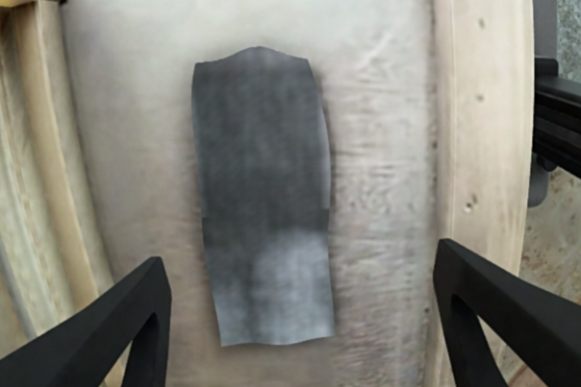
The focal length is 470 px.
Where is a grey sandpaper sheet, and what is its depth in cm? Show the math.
Position in the image: (249, 156)
Edges: (200, 202), (329, 189)
Apparent size = √((329 − 200)² + (202 − 189)²) = 130 px
Real size ≈ 4.6 cm
Distance = focal length × real size / apparent size = 470 × 4.6 / 130 = 16.6 cm
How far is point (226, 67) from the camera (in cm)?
14.7
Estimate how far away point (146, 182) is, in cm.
16.6
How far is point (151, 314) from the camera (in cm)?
10.6
